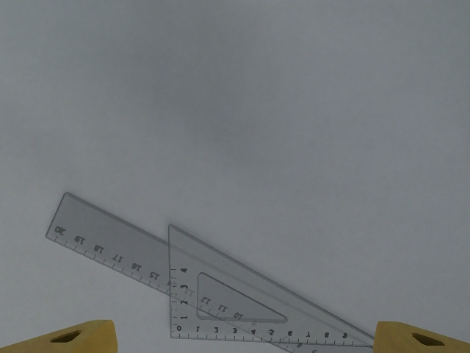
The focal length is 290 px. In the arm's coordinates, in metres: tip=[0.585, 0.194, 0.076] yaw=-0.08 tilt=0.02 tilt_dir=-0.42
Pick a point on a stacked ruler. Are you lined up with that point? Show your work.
Stacked ruler: at (148, 253)
Where the gripper would land: (239, 231)
Error right in the image: about -0.045 m
Error up in the image: about -0.010 m
Image right, in the arm's axes = (cos(yaw), sin(yaw)) = (cos(-0.08), sin(-0.08)) = (0.997, -0.080)
Image up, in the arm's axes = (-sin(yaw), cos(yaw)) = (0.080, 0.997)
Move = error right * image right + error up * image up = -0.045 * (0.997, -0.080) + (-0.010) * (0.080, 0.997) = (-0.046, -0.006) m
Target = tip + move = (0.585, 0.194) + (-0.046, -0.006) = (0.539, 0.188) m
Length of the move = sqrt((-0.046)^2 + (-0.006)^2) = 0.046 m
Lined up (within 0.02 m)? 0.046 >= 0.02, so no
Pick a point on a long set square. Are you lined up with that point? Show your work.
Long set square: at (191, 248)
Where the gripper would land: (239, 231)
Error right in the image: about -0.024 m
Error up in the image: about -0.007 m
Image right, in the arm's axes = (cos(yaw), sin(yaw)) = (cos(-0.08), sin(-0.08)) = (0.997, -0.080)
Image up, in the arm's axes = (-sin(yaw), cos(yaw)) = (0.080, 0.997)
Move = error right * image right + error up * image up = -0.024 * (0.997, -0.080) + (-0.007) * (0.080, 0.997) = (-0.024, -0.005) m
Target = tip + move = (0.585, 0.194) + (-0.024, -0.005) = (0.561, 0.189) m
Length of the move = sqrt((-0.024)^2 + (-0.005)^2) = 0.025 m
Lined up (within 0.02 m)? 0.025 >= 0.02, so no
